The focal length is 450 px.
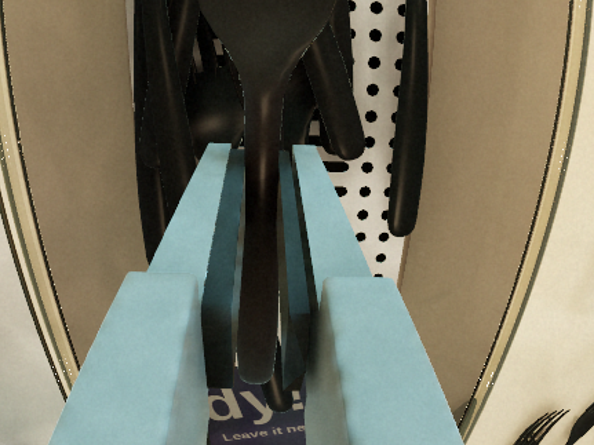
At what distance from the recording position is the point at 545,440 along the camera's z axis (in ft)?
0.76

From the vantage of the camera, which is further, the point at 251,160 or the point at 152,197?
the point at 152,197

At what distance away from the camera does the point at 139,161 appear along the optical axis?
12.2cm

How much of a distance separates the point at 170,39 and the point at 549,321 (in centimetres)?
19.4

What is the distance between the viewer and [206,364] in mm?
45

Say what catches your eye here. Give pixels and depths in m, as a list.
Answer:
- black utensil [401,174]: 0.133 m
- black fork [578,427]: 0.224 m

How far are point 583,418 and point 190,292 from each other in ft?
0.95

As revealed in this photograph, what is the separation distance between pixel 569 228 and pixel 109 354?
184 mm

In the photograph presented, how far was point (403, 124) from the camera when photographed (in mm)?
124

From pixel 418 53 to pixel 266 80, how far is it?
6.5 cm

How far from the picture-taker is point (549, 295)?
0.18m

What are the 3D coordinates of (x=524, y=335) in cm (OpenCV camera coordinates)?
(10.7, 5.1, 18.7)

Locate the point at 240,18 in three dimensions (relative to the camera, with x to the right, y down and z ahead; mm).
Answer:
(-8, -31, 63)

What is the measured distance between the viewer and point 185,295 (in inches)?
1.43

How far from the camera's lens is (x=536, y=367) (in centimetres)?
19.8

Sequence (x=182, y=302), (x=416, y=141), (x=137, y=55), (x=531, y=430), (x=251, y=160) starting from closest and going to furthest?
1. (x=182, y=302)
2. (x=251, y=160)
3. (x=137, y=55)
4. (x=416, y=141)
5. (x=531, y=430)

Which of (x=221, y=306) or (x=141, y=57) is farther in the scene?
(x=141, y=57)

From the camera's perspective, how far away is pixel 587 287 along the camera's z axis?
178 mm
